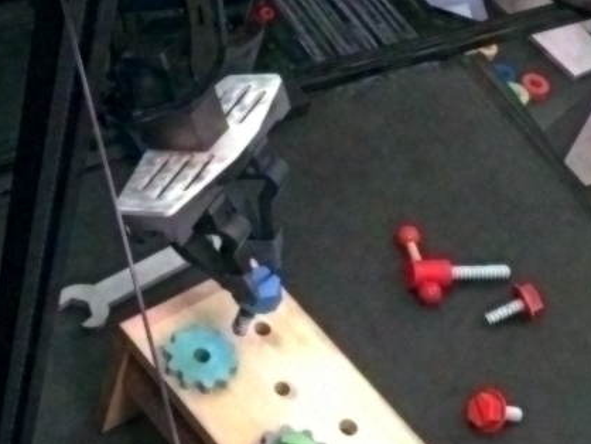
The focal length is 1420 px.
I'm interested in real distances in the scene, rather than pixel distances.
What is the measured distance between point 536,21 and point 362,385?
2.082ft

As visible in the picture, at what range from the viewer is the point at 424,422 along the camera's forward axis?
1.16m

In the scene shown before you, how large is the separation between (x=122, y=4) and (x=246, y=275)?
0.19 m

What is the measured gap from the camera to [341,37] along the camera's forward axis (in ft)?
4.78

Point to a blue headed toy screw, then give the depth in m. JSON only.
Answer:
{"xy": [266, 303], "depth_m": 0.929}

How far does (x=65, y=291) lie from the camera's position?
1146mm

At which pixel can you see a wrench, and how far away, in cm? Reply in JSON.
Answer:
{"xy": [86, 296], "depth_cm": 114.9}

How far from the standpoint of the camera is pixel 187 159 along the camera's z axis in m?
0.86

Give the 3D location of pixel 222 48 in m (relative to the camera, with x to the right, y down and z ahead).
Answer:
(-0.039, -0.093, 0.764)

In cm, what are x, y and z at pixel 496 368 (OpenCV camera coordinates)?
(16.9, 12.3, 122.0)

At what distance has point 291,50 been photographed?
1426 millimetres

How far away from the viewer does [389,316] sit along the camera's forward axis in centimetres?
122.8

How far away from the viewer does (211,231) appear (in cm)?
86.1

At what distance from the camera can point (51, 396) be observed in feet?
3.57

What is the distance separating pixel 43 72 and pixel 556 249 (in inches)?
35.40
